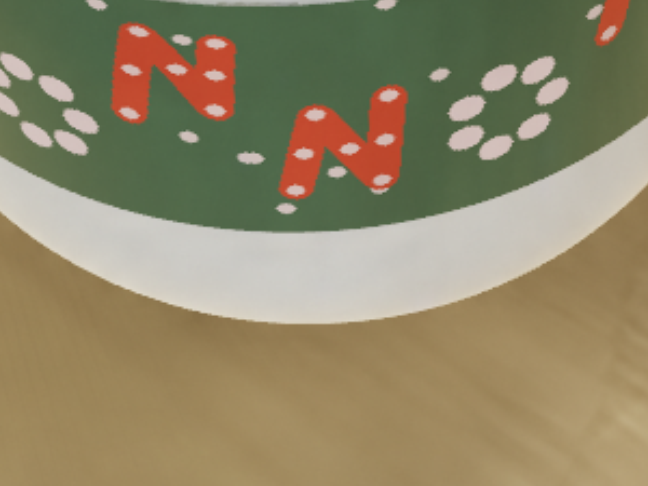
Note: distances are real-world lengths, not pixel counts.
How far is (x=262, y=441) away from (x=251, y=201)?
3.58 inches

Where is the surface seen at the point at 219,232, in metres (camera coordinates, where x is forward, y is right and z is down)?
(0.242, -0.012, -0.001)

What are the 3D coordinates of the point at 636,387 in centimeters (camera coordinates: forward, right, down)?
(32.1, 4.7, 2.2)

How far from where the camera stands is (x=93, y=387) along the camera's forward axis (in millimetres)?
326

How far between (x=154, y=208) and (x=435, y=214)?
31mm

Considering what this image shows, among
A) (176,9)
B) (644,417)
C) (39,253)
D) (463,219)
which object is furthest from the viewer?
(39,253)

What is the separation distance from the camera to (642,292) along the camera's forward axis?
1.081ft

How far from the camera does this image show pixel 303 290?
0.252 metres

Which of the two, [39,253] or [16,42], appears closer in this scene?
[16,42]

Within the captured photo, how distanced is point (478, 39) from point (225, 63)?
2.6 cm

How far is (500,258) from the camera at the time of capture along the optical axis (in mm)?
254

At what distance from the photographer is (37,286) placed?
336 millimetres

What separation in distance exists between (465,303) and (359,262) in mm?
86

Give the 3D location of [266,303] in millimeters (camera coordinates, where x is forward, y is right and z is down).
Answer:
(256, -7, 7)

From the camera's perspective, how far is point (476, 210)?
0.243m

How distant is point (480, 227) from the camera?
0.246m

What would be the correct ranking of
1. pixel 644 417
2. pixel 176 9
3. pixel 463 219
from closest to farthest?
1. pixel 176 9
2. pixel 463 219
3. pixel 644 417

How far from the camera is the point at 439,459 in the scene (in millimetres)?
316

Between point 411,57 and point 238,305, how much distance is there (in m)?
0.054

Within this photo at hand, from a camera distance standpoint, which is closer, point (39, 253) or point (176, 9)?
point (176, 9)

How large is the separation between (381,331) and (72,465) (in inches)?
1.99

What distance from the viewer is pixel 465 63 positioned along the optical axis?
218 mm

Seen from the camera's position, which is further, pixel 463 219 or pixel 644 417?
pixel 644 417
